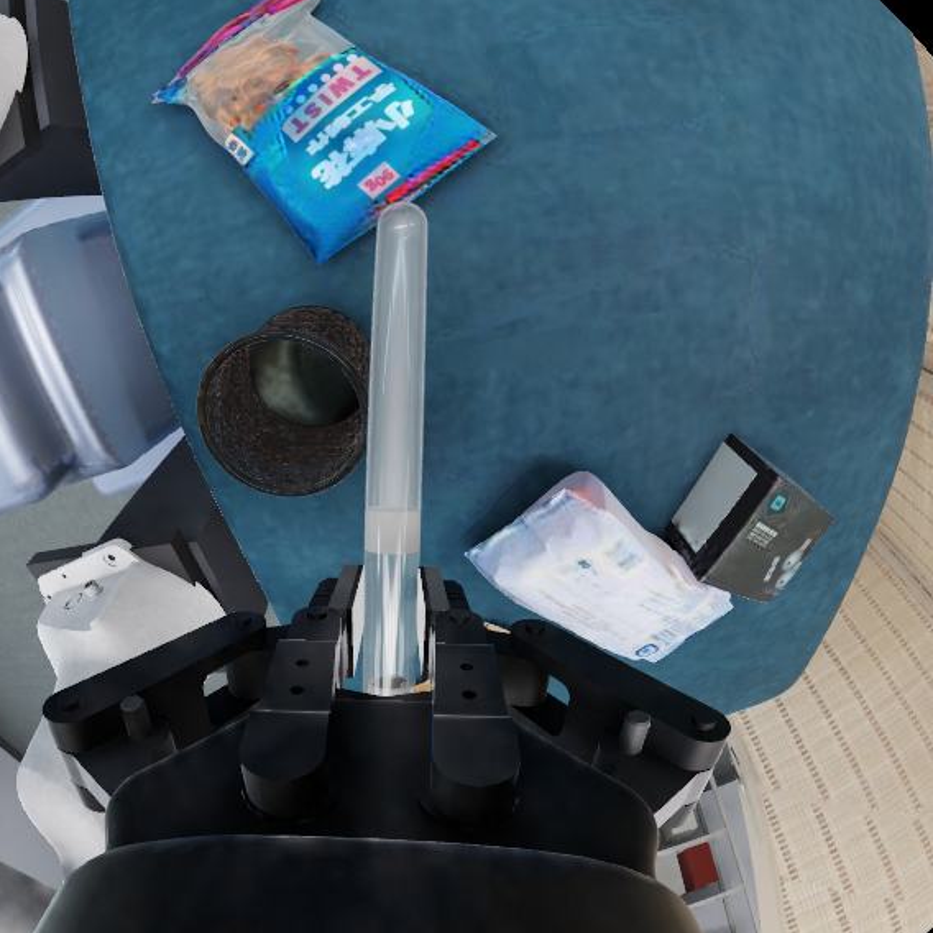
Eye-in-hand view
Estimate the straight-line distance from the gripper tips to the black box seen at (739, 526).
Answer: 28.1 cm
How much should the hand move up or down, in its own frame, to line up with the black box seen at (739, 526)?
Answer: down 1.5 cm
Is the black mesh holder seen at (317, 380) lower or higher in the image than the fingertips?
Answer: higher
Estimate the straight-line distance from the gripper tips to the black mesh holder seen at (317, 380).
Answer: 19.0 cm
